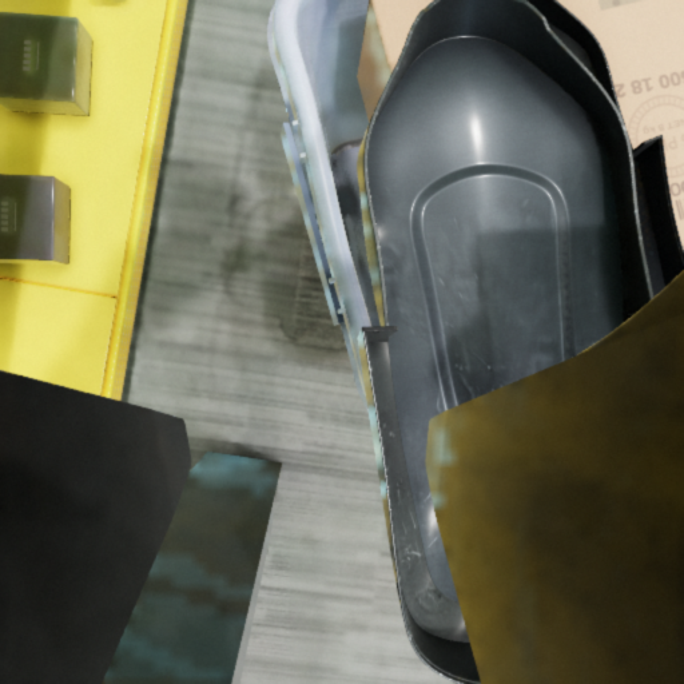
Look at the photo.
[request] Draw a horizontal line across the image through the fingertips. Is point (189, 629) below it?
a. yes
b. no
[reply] a.
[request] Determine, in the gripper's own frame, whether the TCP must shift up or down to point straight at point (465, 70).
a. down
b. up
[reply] b.
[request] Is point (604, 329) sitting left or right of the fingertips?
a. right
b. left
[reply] a.
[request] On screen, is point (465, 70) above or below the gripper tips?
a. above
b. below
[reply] a.
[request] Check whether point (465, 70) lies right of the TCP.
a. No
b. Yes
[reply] b.
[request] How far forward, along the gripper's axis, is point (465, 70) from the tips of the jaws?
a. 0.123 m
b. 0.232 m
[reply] b.
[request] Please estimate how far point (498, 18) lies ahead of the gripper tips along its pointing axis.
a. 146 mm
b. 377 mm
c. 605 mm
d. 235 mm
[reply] d.
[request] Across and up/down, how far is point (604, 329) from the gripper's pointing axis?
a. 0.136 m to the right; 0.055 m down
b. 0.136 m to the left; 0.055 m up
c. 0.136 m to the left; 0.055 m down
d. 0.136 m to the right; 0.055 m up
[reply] a.
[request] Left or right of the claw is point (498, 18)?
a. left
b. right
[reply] b.
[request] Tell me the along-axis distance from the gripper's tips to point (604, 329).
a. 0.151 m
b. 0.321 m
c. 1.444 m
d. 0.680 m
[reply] a.
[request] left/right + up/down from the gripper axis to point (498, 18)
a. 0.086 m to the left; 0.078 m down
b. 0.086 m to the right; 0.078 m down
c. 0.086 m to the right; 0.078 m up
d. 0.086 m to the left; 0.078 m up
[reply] c.
